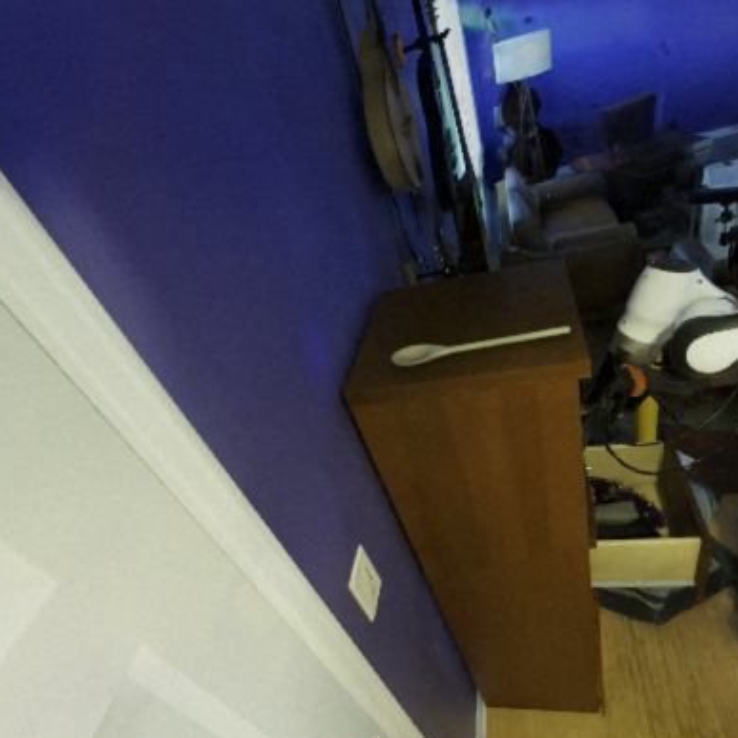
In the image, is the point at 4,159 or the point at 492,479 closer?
the point at 4,159

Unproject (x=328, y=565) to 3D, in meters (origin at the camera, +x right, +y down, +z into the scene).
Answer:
(-0.059, 0.307, 0.727)

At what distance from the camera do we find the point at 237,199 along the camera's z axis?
2.125ft

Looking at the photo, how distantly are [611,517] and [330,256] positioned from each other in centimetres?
90.7

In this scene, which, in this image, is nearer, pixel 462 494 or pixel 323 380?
pixel 323 380

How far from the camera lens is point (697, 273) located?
0.72 m

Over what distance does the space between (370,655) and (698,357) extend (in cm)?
73.7

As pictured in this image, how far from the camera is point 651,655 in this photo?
154.3 centimetres

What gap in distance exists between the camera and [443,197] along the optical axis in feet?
5.12

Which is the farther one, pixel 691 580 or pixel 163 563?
pixel 691 580

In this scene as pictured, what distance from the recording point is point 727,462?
6.612ft

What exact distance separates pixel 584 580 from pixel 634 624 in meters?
0.92

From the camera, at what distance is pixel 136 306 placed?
0.46 meters

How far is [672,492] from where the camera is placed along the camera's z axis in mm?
1109

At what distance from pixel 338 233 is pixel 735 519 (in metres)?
2.01

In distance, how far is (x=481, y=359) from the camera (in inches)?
30.32

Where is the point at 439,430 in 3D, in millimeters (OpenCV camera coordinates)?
(129, 110, 828)
